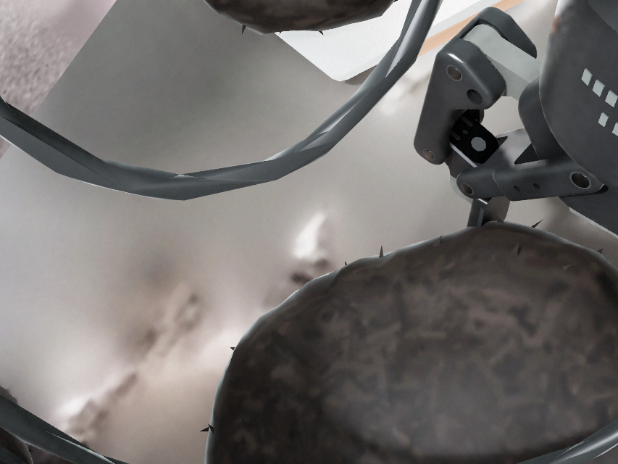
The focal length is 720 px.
Estimate depth: the spot at pixel (254, 462). In cm, please. A rough figure will do. Return JSON. Answer: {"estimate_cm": 29}
Estimate depth: the spot at pixel (295, 151). In cm, please. A rough figure will do. Return JSON. Answer: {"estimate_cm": 13}
Estimate depth: the spot at pixel (29, 417). In cm, please. A rough figure will do. Return JSON. Answer: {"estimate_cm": 17}
Estimate depth: the spot at pixel (478, 175). In cm, please. A rough figure will do. Return JSON. Answer: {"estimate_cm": 26}
Estimate depth: the spot at pixel (324, 328). In cm, please. A rough figure will do. Return JSON. Answer: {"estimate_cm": 29}
Estimate depth: the spot at pixel (314, 391). In cm, please. A rough figure will do. Return JSON. Answer: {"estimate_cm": 29}
